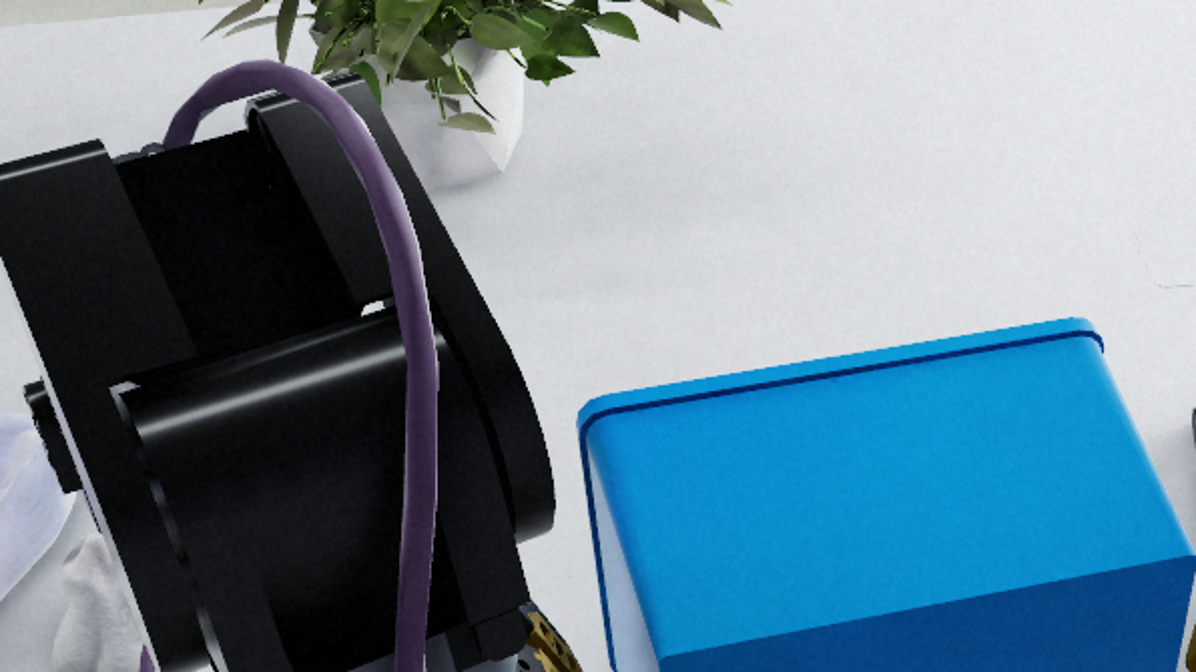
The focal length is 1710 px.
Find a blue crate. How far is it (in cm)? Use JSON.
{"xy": [809, 638], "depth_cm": 66.3}
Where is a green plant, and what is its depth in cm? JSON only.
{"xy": [398, 13], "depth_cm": 112.0}
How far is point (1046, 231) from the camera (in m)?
1.204
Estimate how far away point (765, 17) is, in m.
1.529
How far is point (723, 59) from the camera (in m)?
1.460
